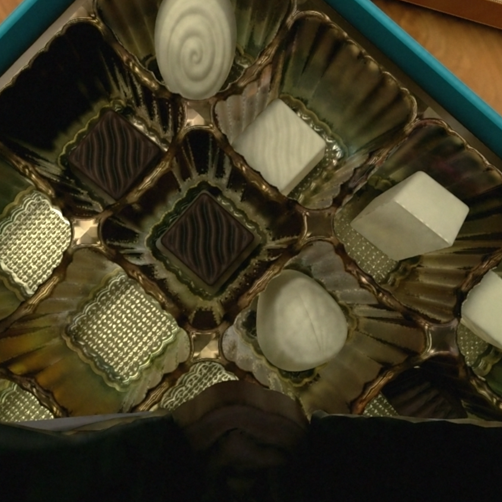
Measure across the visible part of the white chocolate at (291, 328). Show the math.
Physical size ≈ 3.1 cm
Opposite edges: (265, 355), (328, 292)
Size in pixels = √((328 − 265)² + (355 − 292)²) = 89 px
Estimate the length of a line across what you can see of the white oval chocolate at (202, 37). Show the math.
Physical size ≈ 2.6 cm
Opposite edges: (154, 37), (236, 37)
Size in pixels = 236 − 154 = 82 px
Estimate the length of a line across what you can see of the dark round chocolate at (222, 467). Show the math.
Physical size ≈ 2.4 cm
Opposite edges: (167, 467), (316, 467)
Size in pixels = 316 − 167 = 149 px
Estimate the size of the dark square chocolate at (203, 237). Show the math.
Physical size ≈ 2.8 cm
Opposite edges: (178, 215), (237, 268)
Size in pixels = √((237 − 178)² + (268 − 215)²) = 79 px
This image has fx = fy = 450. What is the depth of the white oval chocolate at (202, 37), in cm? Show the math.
Distance from the camera = focal length × physical size / size in pixels = 450 × 2.6 / 82 = 14.3 cm
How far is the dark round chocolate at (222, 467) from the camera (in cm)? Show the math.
Distance from the camera = focal length × physical size / size in pixels = 450 × 2.4 / 149 = 7.2 cm
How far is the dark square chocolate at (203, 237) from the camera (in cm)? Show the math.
Distance from the camera = focal length × physical size / size in pixels = 450 × 2.8 / 79 = 15.9 cm
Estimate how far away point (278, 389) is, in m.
0.136
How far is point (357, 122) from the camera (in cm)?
14.7
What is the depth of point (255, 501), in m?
0.068
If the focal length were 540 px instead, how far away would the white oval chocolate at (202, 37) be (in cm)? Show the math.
Distance from the camera = focal length × physical size / size in pixels = 540 × 2.6 / 82 = 17.1 cm
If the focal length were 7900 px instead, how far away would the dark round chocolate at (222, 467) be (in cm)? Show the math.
Distance from the camera = focal length × physical size / size in pixels = 7900 × 2.4 / 149 = 127.2 cm
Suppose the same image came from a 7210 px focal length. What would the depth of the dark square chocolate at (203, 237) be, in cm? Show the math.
Distance from the camera = focal length × physical size / size in pixels = 7210 × 2.8 / 79 = 255.5 cm
